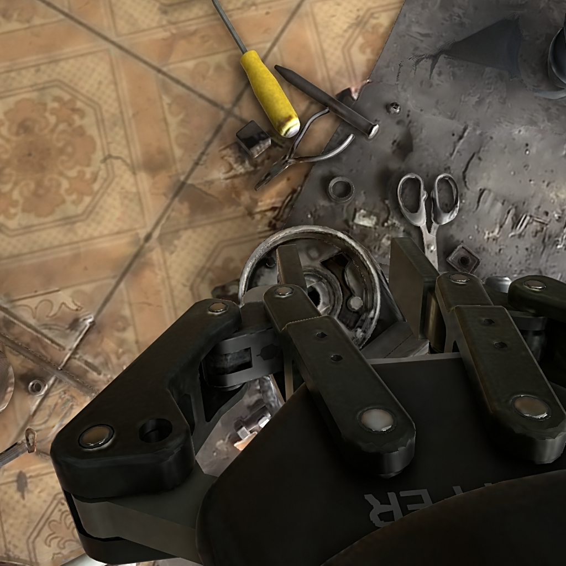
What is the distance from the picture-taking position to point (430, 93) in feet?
1.585

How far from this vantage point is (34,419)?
465mm

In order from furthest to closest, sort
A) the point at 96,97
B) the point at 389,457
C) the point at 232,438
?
the point at 96,97
the point at 232,438
the point at 389,457

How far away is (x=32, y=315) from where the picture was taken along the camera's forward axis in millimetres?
472

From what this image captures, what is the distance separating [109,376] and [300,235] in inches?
11.15

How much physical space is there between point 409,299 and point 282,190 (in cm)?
34.8

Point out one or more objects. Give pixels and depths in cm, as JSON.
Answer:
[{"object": "black block", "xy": [258, 140], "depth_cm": 46.6}, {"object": "small pliers", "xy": [271, 176], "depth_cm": 47.4}, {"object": "cold chisel", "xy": [320, 94], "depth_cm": 47.3}, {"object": "grey scissors", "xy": [440, 216], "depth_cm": 46.5}]

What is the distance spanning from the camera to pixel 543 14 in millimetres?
489

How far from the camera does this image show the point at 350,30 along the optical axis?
494 mm

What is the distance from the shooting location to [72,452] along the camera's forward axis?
0.077 meters

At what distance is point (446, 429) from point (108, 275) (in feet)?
1.470

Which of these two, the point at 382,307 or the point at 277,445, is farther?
the point at 382,307

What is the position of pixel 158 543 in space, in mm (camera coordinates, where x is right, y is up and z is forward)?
(-21, -44, 79)

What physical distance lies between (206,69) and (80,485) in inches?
19.41

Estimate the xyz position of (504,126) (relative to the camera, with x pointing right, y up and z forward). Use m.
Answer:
(0.229, 0.162, 0.480)

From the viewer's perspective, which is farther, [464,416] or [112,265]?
[112,265]

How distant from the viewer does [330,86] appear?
19.24 inches

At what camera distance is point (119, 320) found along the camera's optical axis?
0.472m
